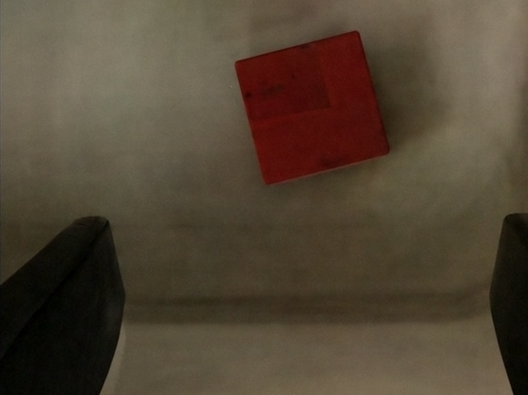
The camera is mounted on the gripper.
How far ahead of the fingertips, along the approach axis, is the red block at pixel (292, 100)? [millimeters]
Approximately 125 millimeters.
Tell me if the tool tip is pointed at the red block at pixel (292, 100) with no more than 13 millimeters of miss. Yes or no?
No.
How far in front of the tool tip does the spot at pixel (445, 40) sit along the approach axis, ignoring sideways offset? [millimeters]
Approximately 185 millimeters.
